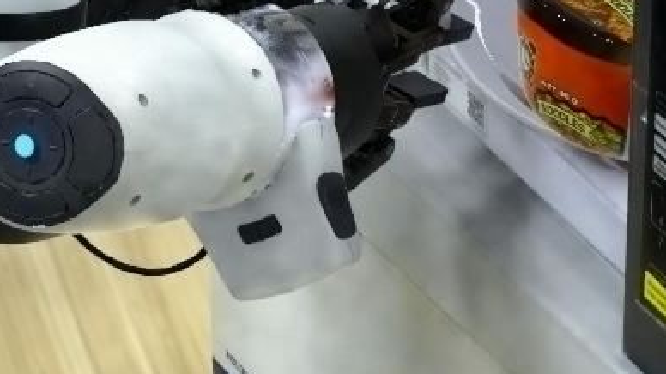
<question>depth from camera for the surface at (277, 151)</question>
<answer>1.47 metres</answer>
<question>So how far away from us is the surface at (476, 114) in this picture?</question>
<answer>1.72 metres</answer>
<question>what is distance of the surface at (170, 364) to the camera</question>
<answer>2.11 metres</answer>
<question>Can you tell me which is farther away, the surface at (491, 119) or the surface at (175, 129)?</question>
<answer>the surface at (491, 119)</answer>
